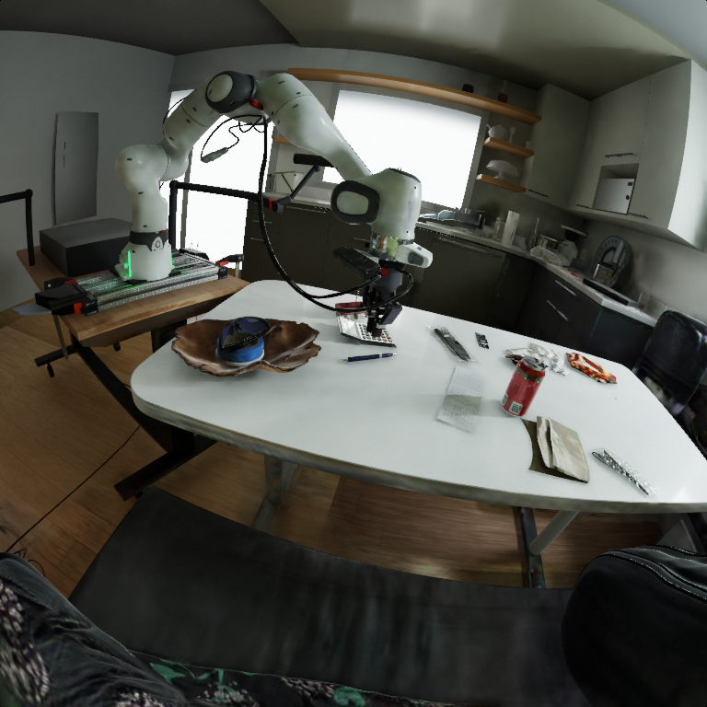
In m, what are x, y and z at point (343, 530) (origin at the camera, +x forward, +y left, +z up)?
(1.153, 0.036, -0.653)

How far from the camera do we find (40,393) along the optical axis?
1.315 m

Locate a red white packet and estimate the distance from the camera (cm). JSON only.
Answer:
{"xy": [603, 375], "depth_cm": 92.9}

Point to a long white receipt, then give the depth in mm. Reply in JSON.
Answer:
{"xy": [467, 413], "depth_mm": 661}

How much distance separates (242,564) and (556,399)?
809mm

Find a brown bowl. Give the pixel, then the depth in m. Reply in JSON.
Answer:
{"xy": [275, 347], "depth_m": 0.727}

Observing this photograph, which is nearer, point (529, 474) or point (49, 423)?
point (529, 474)

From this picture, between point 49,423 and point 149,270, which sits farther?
point 49,423

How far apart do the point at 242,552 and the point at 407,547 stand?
2.629 feet

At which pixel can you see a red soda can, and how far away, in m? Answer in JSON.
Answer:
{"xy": [526, 388], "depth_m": 0.642}

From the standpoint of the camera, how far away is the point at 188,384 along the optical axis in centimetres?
59.2

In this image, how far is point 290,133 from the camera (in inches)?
23.81

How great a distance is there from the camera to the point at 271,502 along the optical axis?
1145 mm

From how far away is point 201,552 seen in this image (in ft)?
1.649

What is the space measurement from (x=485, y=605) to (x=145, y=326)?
1.027 m

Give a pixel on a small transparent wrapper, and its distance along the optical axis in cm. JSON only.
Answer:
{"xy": [602, 457], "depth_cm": 56.9}

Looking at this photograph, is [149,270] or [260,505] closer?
[149,270]

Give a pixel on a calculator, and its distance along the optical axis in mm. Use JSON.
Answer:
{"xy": [360, 332], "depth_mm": 872}

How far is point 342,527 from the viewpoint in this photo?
1.163 m

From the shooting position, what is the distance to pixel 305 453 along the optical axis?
1.665 feet

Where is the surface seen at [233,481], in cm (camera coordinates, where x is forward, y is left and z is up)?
(123.5, 47.4, -50.6)

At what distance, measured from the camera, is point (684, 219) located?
1.114 m

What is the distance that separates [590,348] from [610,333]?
145 millimetres
